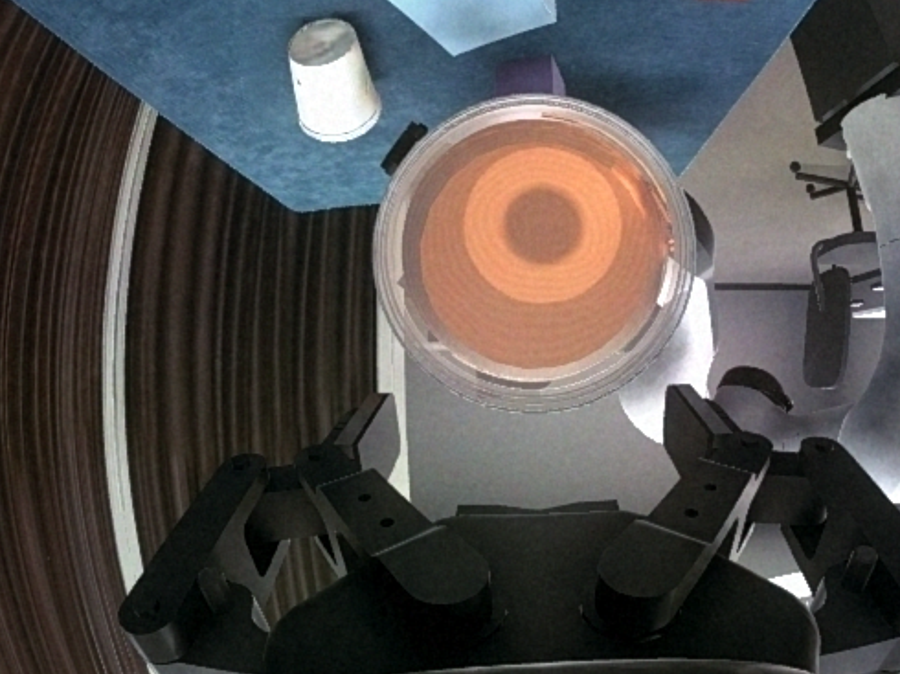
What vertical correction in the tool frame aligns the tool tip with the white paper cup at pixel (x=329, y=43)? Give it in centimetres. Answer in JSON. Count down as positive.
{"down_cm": -19.1}
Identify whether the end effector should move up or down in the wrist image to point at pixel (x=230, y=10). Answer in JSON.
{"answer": "up"}
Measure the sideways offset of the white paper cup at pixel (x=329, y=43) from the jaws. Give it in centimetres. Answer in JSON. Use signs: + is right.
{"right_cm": -14.1}
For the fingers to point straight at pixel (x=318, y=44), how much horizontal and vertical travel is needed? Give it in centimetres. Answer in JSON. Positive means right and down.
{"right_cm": -14.9, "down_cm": -19.0}
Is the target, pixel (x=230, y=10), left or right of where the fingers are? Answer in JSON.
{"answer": "left"}
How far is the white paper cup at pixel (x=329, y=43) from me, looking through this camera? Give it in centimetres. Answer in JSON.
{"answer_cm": 28.4}
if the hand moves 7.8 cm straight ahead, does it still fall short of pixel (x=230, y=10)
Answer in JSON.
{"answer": true}
